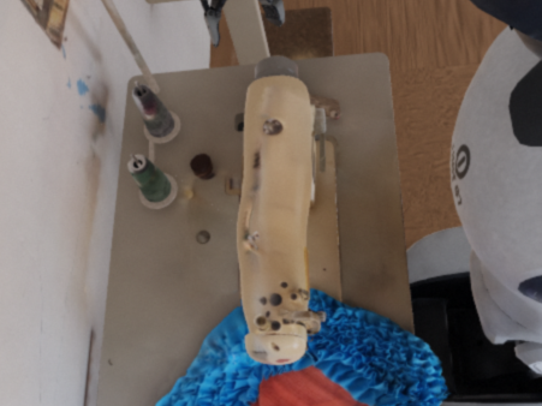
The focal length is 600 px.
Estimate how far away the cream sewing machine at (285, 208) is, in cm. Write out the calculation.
Physical size ≈ 44.8 cm
Endpoints: (278, 75), (294, 362)
Size in the image = sqrt((294 - 278)^2 + (362 - 75)^2) = 287 px
Distance = focal length * physical size / size in the image = 600 * 44.8 / 287 = 93.7 cm
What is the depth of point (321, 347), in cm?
99.9
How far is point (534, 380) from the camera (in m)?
1.541
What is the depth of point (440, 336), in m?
1.543
